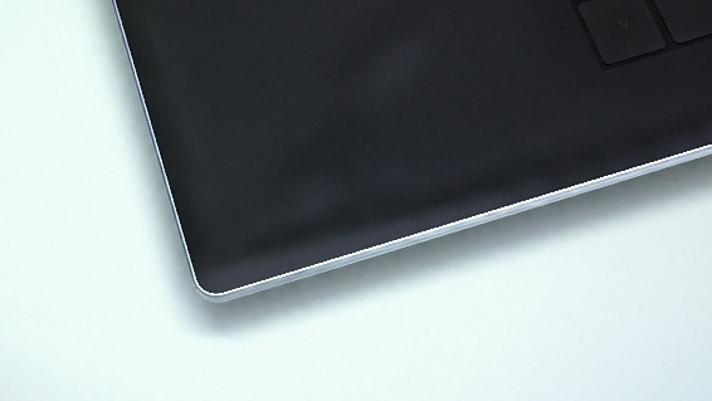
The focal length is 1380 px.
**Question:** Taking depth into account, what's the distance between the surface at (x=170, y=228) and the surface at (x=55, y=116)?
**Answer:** About 1.8 inches

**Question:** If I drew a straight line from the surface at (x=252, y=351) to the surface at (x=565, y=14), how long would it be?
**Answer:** About 4.5 inches

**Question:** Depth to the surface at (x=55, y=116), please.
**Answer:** About 13.9 inches

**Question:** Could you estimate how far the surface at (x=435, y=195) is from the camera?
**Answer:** About 12.9 inches

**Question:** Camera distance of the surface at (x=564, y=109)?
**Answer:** About 13.2 inches

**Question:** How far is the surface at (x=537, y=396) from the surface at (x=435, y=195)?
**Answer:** About 2.0 inches

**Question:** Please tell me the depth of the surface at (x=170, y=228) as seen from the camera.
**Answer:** About 13.4 inches

